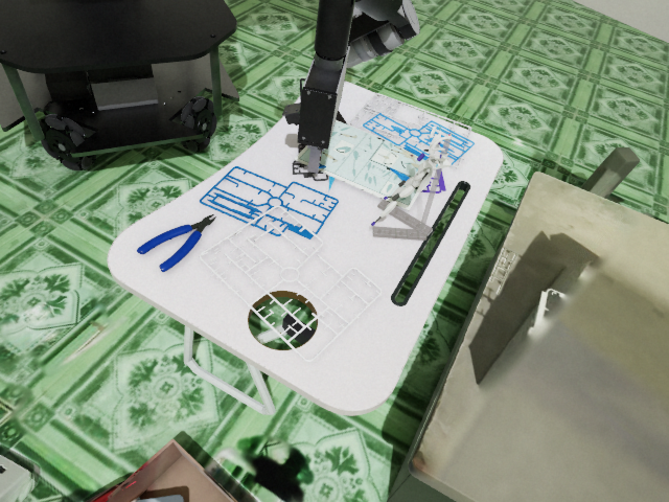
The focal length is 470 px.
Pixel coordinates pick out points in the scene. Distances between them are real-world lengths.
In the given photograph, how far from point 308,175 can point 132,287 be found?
328 mm

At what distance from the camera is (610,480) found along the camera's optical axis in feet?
1.793

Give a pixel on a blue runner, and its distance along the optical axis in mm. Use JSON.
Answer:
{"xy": [249, 217], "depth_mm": 696}

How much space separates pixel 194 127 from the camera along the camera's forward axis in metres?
1.133

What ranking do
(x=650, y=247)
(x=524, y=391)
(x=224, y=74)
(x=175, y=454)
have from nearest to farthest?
(x=524, y=391), (x=175, y=454), (x=650, y=247), (x=224, y=74)

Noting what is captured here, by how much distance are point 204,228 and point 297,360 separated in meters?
0.241

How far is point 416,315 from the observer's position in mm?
624

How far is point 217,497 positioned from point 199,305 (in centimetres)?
32.0

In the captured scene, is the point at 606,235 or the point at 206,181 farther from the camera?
the point at 606,235

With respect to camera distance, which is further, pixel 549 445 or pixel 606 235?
pixel 606 235

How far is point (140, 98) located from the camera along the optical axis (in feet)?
3.589

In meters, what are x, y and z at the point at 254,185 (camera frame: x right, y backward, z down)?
(-0.128, -0.747, -0.104)

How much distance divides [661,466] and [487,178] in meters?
0.490

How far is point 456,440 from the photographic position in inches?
21.82

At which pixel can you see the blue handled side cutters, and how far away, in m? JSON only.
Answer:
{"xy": [192, 242], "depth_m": 0.644}

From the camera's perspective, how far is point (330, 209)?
0.733 metres

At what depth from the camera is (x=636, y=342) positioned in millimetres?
681

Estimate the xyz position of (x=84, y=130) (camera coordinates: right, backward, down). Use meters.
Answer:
(-0.576, -1.076, -0.278)

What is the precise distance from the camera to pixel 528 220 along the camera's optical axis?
2.702ft

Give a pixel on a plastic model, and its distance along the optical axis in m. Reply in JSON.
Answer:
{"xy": [408, 220], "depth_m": 0.729}
